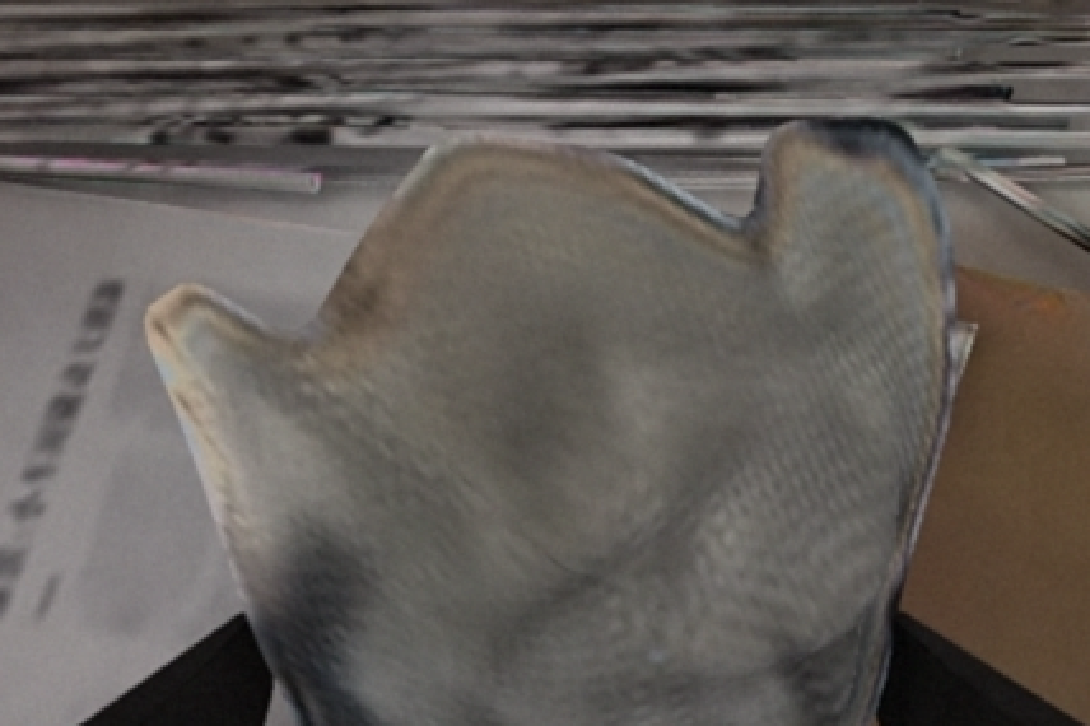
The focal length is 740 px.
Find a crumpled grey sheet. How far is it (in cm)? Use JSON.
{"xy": [612, 686], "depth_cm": 8.1}
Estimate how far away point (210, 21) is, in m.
0.277
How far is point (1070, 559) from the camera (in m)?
0.204
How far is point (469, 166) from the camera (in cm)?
10.5
